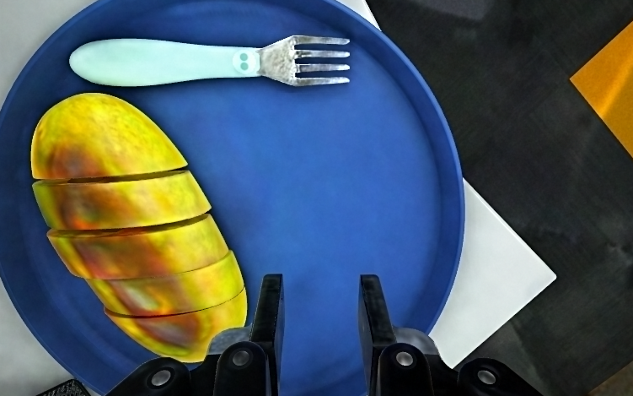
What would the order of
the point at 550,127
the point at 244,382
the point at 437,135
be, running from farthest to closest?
1. the point at 550,127
2. the point at 437,135
3. the point at 244,382

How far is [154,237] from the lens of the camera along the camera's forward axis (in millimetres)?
177

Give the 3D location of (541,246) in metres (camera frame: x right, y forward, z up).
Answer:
(0.802, 1.332, -0.171)

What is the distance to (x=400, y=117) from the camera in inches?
7.84

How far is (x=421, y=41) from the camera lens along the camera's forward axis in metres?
1.178

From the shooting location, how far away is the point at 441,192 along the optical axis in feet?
0.678

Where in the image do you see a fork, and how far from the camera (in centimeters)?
[116, 54], 17.9 centimeters

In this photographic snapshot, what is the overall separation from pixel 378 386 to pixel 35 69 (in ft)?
0.659

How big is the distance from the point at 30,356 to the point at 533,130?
54.61 inches

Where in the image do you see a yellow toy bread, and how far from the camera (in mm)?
(152, 240), 176 mm

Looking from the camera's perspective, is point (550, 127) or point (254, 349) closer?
point (254, 349)

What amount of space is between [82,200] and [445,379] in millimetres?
165

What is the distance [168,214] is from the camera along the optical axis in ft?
0.589

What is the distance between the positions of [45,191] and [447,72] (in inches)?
48.26

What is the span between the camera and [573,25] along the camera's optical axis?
1168 millimetres

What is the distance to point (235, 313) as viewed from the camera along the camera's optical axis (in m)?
0.203

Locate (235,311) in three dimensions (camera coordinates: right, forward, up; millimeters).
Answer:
(-44, 203, -61)

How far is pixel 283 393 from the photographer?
0.232m

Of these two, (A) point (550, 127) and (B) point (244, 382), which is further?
(A) point (550, 127)
